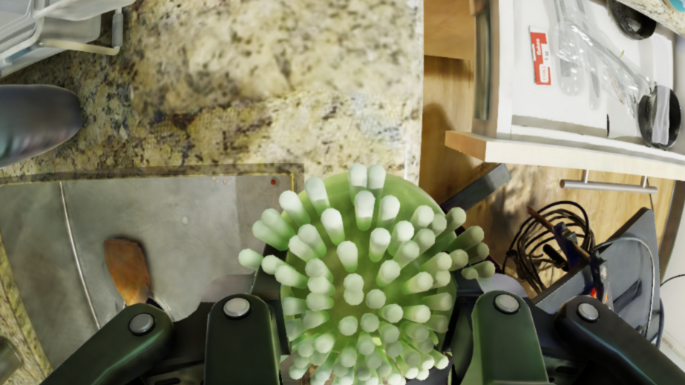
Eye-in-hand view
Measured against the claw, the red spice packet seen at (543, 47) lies right.
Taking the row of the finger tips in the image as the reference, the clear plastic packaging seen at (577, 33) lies above it.
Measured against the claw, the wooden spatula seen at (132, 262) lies left.
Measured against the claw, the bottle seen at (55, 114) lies left.
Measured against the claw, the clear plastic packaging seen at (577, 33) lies right.
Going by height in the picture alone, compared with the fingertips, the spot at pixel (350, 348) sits lower.
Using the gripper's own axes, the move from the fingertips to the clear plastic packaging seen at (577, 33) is 28.6 cm right, 11.4 cm up and 26.8 cm forward.
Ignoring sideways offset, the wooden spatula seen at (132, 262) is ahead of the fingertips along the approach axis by 25.0 cm.
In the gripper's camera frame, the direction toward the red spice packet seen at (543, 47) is up.
